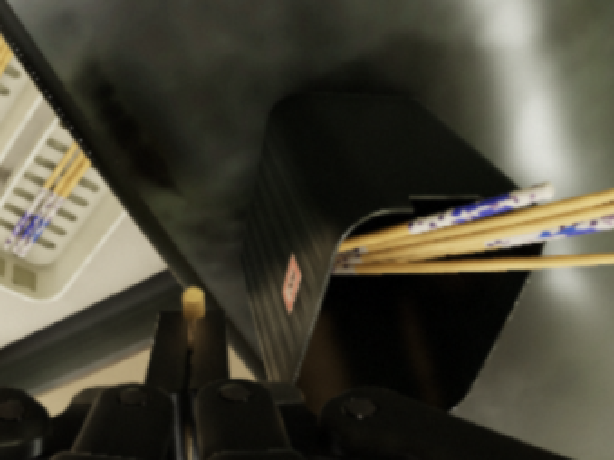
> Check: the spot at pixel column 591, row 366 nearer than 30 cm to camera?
No
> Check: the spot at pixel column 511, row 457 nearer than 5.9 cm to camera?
No
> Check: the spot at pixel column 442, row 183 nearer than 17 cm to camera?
No
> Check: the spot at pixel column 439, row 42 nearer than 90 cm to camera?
Yes
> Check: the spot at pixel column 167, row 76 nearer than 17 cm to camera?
No
